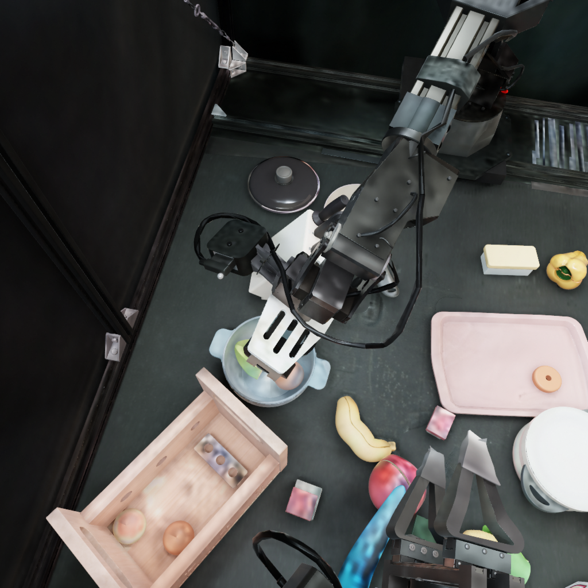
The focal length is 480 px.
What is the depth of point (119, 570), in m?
0.47
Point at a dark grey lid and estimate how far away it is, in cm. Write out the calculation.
Pixel: (291, 192)
Opposite edges: (247, 184), (319, 184)
Apparent size = 319 - 247 = 72 px
Physical size ≈ 12.1 cm
Depth = focal length · physical size / apparent size = 480 · 12.1 / 72 = 80.7 cm
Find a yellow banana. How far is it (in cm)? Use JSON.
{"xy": [364, 439], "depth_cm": 58.7}
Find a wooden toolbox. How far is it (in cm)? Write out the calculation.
Pixel: (177, 483)
Opposite edges: (136, 457), (218, 542)
Apparent size = √((218 - 136)² + (542 - 457)²) = 118 px
Physical size ≈ 12.8 cm
Depth = focal length · physical size / apparent size = 480 · 12.8 / 118 = 52.1 cm
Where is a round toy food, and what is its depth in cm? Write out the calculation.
Pixel: (127, 530)
Opposite edges: (115, 519), (143, 533)
Apparent size = √((143 - 115)² + (533 - 519)²) = 31 px
Physical size ≈ 3.6 cm
Depth = focal length · physical size / apparent size = 480 · 3.6 / 31 = 55.7 cm
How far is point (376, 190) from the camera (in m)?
0.37
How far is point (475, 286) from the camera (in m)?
0.73
